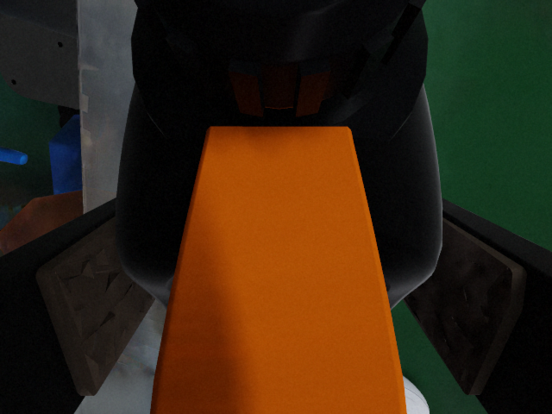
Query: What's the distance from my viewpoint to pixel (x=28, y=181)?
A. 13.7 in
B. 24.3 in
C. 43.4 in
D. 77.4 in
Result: C. 43.4 in
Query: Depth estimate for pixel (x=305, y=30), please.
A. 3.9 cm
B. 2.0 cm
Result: B. 2.0 cm
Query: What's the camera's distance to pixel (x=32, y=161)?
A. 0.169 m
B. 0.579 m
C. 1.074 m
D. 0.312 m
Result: C. 1.074 m
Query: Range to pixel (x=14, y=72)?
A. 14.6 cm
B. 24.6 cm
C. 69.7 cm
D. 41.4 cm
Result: C. 69.7 cm
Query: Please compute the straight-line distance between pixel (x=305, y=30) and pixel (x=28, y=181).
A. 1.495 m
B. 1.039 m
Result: A. 1.495 m
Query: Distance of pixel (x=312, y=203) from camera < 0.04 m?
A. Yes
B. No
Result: A. Yes
